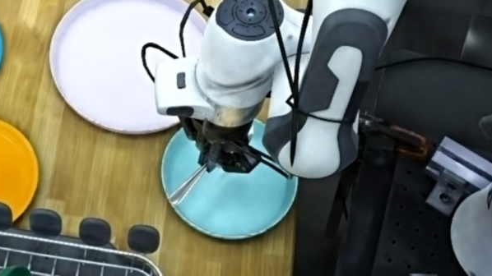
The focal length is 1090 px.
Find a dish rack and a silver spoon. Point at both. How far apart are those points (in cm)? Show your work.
Dish rack: pixel (102, 259), depth ~ 141.0 cm
Silver spoon: pixel (197, 175), depth ~ 142.5 cm
Offset in the image plane ~ 16.2 cm
Depth offset = 142.5 - 141.0 = 1.5 cm
Straight-line distance = sqrt(offset in the image plane**2 + depth offset**2) = sqrt(16.2**2 + 1.5**2) = 16.3 cm
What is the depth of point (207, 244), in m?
1.448
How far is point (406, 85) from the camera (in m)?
1.539
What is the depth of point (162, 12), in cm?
164.3
